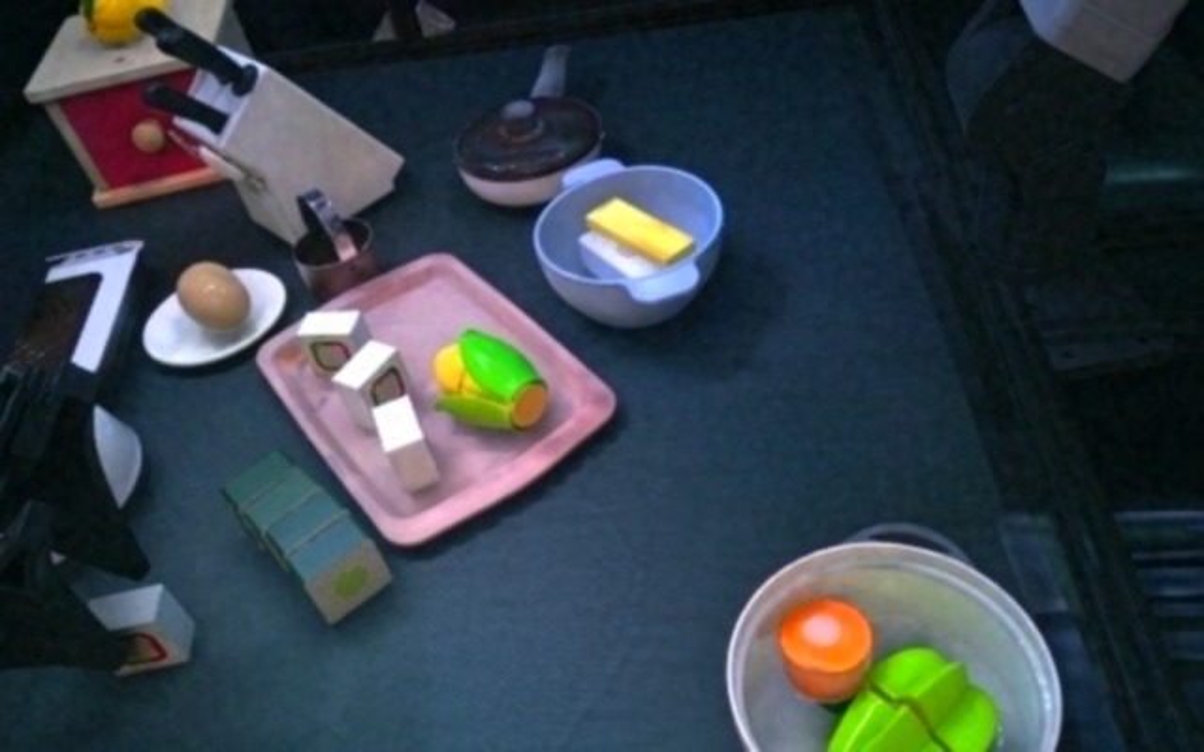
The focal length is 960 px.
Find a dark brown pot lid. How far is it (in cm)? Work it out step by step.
Position in the image: (501, 147)
Opposite edges: (453, 157), (601, 120)
Span in the image = √((601 - 453)² + (157 - 120)²) = 153 px
Physical span ≈ 11.4 cm
Distance = focal length × physical span / span in the image = 960 × 11.4 / 153 = 71.5 cm
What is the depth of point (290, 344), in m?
0.626
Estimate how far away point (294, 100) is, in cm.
66.2
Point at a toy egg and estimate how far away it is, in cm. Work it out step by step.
Position in the image: (217, 313)
Opposite edges: (186, 269), (241, 325)
Span in the image = √((241 - 186)² + (325 - 269)²) = 78 px
Physical span ≈ 5.3 cm
Distance = focal length × physical span / span in the image = 960 × 5.3 / 78 = 65.2 cm
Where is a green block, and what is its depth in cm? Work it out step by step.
Position in the image: (294, 527)
Opposite edges: (278, 556), (336, 498)
Span in the image = √((336 - 278)² + (556 - 498)²) = 82 px
Physical span ≈ 3.9 cm
Distance = focal length × physical span / span in the image = 960 × 3.9 / 82 = 45.7 cm
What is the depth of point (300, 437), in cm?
57.6
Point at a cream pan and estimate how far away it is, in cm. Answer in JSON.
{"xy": [537, 196], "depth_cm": 69.4}
